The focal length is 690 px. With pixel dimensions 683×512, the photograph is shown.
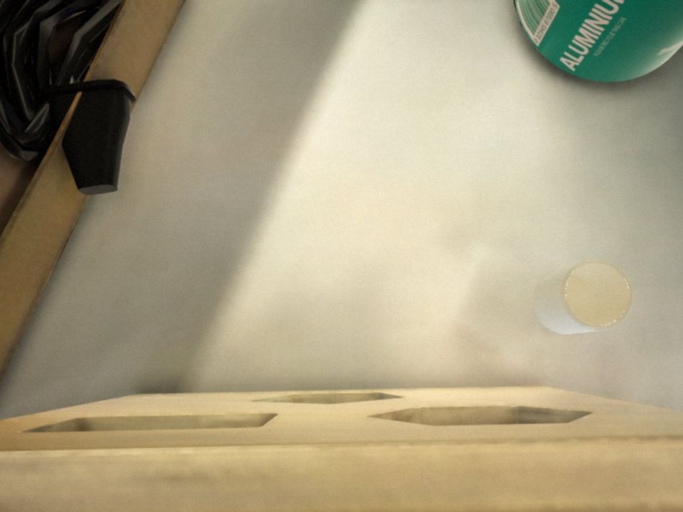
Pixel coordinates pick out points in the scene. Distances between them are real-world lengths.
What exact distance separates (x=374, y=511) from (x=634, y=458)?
36 millimetres

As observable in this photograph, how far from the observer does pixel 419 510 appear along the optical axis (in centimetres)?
9.2

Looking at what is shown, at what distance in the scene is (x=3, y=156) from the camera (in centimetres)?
22.6

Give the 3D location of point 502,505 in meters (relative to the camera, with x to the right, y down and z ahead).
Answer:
(0.022, 0.034, 0.092)

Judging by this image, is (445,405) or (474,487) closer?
(474,487)

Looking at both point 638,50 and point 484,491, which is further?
point 638,50

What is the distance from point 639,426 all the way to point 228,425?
82mm

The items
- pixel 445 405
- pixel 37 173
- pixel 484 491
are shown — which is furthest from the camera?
pixel 37 173

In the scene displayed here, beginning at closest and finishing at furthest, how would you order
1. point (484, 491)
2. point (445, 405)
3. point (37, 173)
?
point (484, 491), point (445, 405), point (37, 173)

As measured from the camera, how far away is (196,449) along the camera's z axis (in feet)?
0.314

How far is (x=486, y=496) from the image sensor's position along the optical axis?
3.64 inches

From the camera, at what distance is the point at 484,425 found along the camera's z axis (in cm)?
11.4

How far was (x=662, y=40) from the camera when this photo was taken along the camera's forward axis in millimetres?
207

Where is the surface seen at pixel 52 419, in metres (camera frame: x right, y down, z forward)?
(-0.059, 0.033, 0.144)

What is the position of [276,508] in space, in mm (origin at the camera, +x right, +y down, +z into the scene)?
(-9, 34, 93)

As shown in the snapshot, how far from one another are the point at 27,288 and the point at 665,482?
0.199 metres

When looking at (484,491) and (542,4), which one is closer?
(484,491)

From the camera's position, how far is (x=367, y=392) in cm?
21.6

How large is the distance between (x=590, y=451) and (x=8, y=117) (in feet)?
0.607

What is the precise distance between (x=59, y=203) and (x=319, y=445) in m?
0.159

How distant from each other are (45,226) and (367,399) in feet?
0.373

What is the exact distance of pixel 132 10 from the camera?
0.707 feet

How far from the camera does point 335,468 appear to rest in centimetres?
9.3
